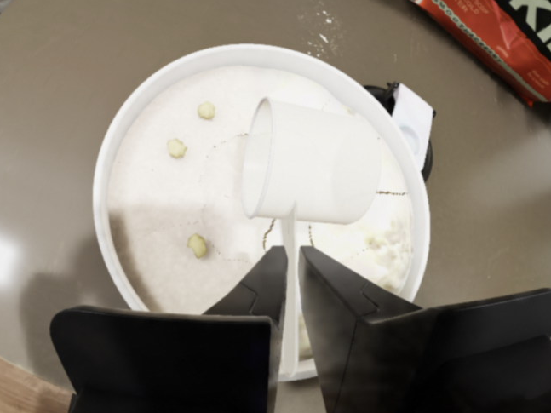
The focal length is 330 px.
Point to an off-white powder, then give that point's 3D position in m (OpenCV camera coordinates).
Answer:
[140, 209], at (-0.057, 0.001, 0.131)

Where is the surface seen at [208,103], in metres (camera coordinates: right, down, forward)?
(-0.032, -0.050, 0.151)

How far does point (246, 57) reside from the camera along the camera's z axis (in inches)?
6.46

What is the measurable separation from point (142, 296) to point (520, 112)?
1.773ft

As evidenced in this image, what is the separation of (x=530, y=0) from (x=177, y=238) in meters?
0.451

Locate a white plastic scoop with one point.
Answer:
(323,162)

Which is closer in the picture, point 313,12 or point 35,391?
point 313,12

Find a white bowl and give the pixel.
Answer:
[140,102]

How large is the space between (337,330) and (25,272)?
17.9cm

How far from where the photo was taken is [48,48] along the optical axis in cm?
18.9

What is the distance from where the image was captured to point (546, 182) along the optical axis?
1.201 feet

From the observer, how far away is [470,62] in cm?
37.4

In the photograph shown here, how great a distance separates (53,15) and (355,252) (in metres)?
0.291

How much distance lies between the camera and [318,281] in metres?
0.081

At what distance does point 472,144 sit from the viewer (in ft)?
1.022

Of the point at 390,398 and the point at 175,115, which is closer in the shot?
the point at 390,398

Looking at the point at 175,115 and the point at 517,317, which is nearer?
the point at 517,317

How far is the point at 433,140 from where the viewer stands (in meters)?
0.287

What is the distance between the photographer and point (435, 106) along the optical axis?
306mm

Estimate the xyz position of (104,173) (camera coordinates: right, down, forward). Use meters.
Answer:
(-0.069, -0.013, 0.120)
